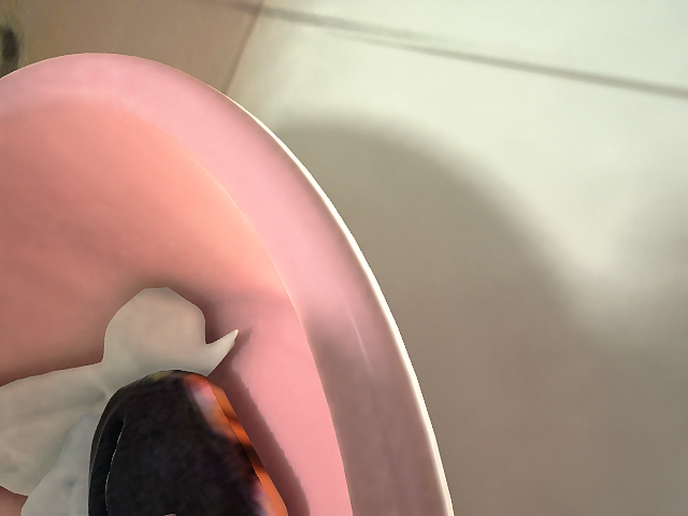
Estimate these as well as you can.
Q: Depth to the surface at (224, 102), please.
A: 14.7cm.
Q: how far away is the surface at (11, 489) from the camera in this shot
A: 29.5cm.
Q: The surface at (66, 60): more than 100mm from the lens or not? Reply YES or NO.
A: YES.
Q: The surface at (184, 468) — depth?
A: 23.3cm.
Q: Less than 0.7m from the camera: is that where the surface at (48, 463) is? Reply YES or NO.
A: YES.
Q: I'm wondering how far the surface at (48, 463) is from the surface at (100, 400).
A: 3.8cm.
